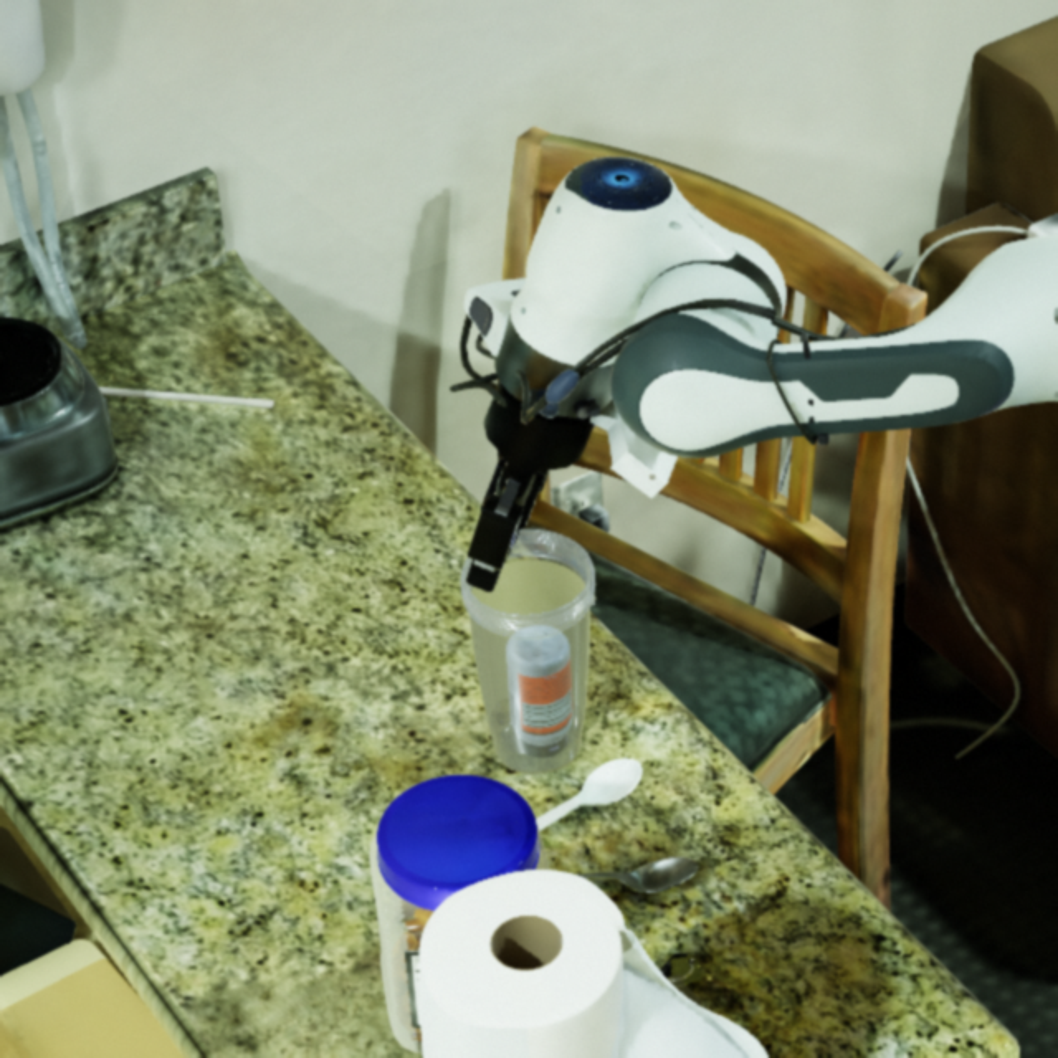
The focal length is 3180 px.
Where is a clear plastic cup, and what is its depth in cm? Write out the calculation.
Location: (539, 645)
Opposite edges: (528, 529), (528, 773)
Size in pixels = 773 - 529 = 244 px
Physical size: about 19.8 cm
Distance from the camera = focal length * physical size / size in pixels = 3180 * 19.8 / 244 = 258.0 cm
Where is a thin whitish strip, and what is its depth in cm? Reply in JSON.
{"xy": [184, 395], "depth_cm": 289.5}
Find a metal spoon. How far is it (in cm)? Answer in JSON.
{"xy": [658, 881], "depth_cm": 242.0}
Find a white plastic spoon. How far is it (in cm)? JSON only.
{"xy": [615, 784], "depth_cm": 249.9}
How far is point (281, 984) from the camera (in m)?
2.362
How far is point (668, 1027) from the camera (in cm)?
204.3
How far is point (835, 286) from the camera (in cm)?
292.3
